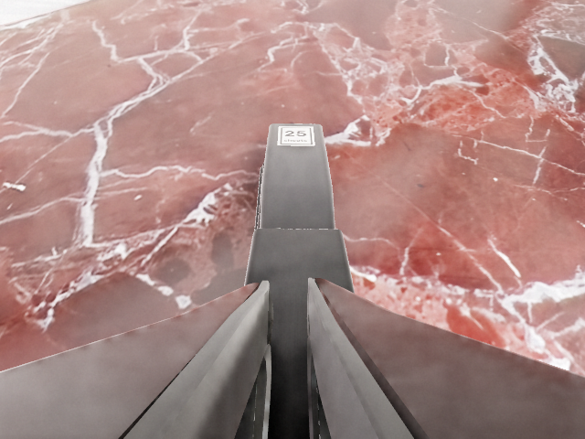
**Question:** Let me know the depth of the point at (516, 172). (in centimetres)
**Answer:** 21.0 cm

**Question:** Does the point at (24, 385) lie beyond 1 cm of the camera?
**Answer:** Yes

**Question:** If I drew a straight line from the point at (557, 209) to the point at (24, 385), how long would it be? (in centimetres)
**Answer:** 22.4 cm

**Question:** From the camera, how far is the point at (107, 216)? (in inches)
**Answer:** 7.7 in

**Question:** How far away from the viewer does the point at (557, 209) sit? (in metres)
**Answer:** 0.197 m

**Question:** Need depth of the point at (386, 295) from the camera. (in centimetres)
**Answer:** 17.2 cm

